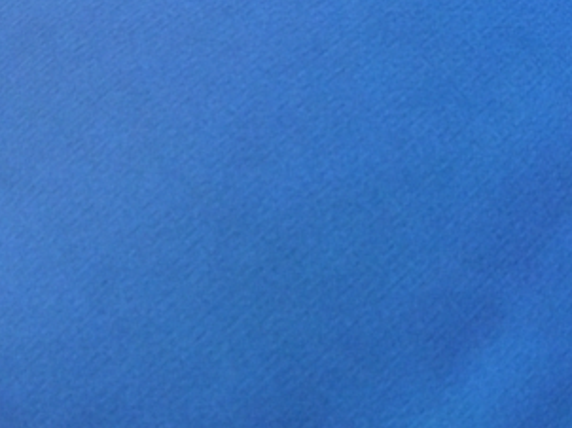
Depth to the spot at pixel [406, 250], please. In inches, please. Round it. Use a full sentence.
Judging by eye, the spot at pixel [406, 250] is 4in from the camera.
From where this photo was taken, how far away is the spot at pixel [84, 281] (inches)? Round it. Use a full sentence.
From the viewpoint of this photo, the spot at pixel [84, 281] is 4in away.
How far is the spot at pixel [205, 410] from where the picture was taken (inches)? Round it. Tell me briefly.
The depth of the spot at pixel [205, 410] is 4in.
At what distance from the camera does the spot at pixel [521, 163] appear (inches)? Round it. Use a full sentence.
The distance between the lens and the spot at pixel [521, 163] is 4in.
